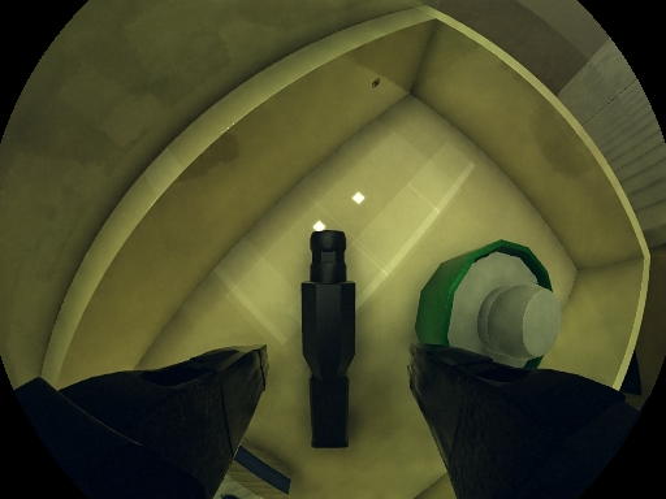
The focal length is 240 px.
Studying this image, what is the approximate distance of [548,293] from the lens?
0.189 feet

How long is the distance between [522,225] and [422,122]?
0.09 metres

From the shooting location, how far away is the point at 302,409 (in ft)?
0.31

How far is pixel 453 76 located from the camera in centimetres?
9.4

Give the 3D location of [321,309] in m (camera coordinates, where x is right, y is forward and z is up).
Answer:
(-0.004, 0.081, -0.021)

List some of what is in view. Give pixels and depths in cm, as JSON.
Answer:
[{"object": "green round container", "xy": [453, 274], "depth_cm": 8.2}, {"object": "black mouthpiece", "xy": [325, 406], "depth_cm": 8.4}]

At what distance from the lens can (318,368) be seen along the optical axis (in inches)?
3.21

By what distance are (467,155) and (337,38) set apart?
9.9cm

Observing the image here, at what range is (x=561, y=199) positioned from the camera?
0.303ft

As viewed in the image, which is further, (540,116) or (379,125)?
(379,125)

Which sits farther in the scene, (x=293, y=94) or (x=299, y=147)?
(x=299, y=147)

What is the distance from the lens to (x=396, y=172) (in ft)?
0.38

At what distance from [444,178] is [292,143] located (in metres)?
0.08

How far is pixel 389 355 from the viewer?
0.10m

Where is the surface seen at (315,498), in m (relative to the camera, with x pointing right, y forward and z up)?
(-0.010, 0.082, -0.138)

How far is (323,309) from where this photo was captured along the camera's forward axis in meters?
0.08

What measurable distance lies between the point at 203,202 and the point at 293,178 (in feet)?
0.16

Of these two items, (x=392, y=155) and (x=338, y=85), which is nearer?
(x=338, y=85)
